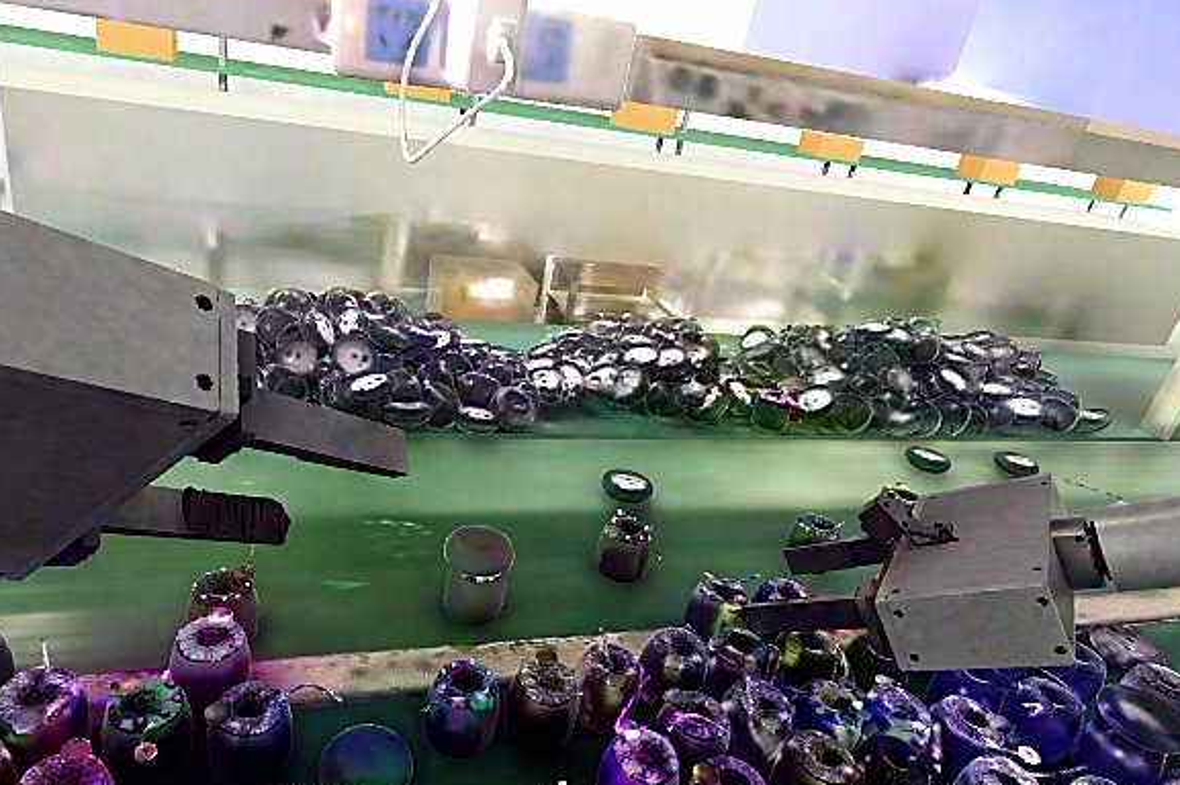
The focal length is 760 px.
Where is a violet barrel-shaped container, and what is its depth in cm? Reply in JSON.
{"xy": [651, 767], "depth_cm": 48.6}
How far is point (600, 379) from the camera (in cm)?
107.6
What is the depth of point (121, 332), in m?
0.199
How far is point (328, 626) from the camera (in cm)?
62.6
